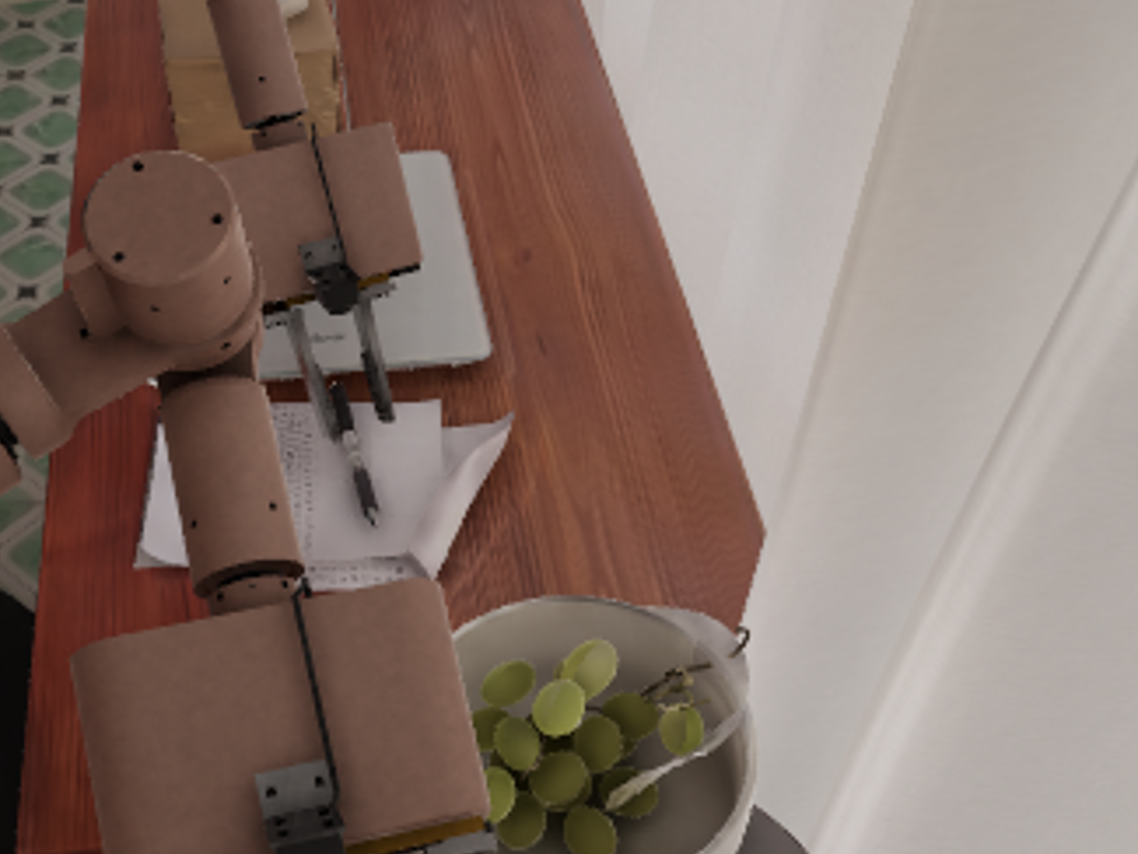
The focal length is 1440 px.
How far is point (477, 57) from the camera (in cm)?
139.1
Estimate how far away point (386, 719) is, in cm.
55.0
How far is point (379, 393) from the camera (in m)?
0.98
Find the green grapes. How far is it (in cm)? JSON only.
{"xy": [540, 768], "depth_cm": 65.2}
